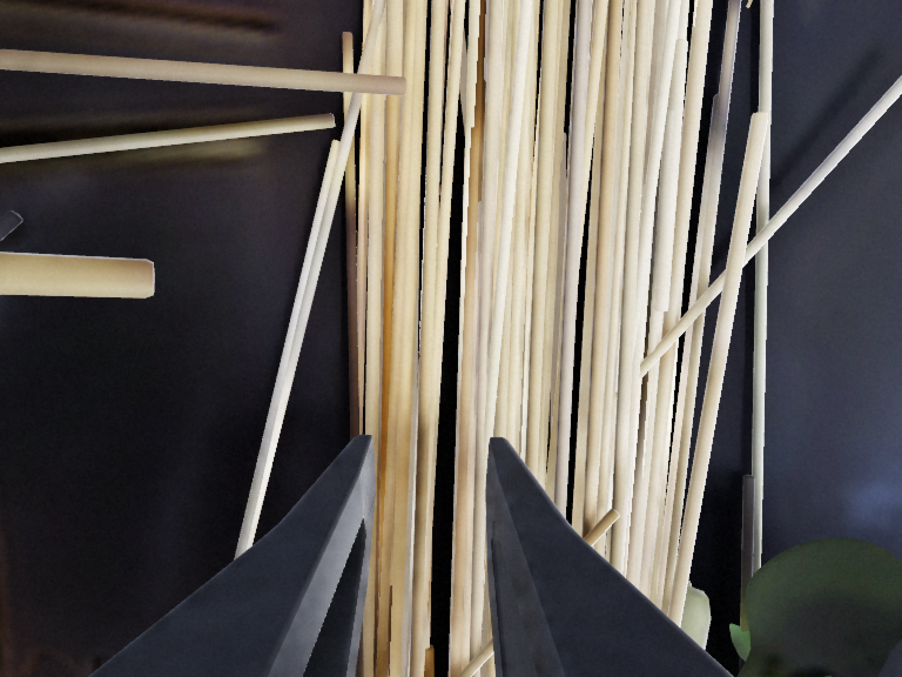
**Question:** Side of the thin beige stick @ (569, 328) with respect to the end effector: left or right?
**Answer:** Right

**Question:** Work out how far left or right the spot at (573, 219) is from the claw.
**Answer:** Right by 28 mm

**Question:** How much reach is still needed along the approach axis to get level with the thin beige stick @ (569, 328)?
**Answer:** 20 mm

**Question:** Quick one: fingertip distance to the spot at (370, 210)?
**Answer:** 51 mm

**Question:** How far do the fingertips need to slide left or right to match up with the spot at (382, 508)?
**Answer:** Left by 11 mm

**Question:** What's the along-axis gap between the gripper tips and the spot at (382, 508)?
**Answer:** 7 mm

